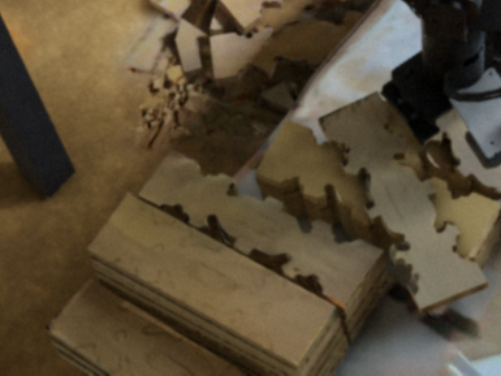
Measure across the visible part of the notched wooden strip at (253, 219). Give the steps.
Physical size: about 23.5 cm
Opposite edges: (158, 166), (366, 283)
Size in the image = sqrt((366 - 158)^2 + (283 - 166)^2) = 239 px
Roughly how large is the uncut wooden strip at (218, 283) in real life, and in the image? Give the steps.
Physical size: about 23.5 cm
Opposite edges: (106, 221), (318, 339)
Size in the image = sqrt((318 - 106)^2 + (339 - 221)^2) = 243 px
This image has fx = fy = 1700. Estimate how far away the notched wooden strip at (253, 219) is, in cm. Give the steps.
Distance = focal length * physical size / size in the image = 1700 * 23.5 / 239 = 167.2 cm
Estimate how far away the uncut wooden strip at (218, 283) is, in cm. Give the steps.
Distance = focal length * physical size / size in the image = 1700 * 23.5 / 243 = 164.4 cm
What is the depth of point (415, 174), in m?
1.600
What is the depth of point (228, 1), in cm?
202.1
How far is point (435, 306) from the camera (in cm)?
154.2
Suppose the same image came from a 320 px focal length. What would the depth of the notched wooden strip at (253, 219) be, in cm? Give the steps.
Distance = focal length * physical size / size in the image = 320 * 23.5 / 239 = 31.5 cm
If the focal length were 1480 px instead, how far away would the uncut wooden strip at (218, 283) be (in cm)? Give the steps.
Distance = focal length * physical size / size in the image = 1480 * 23.5 / 243 = 143.1 cm
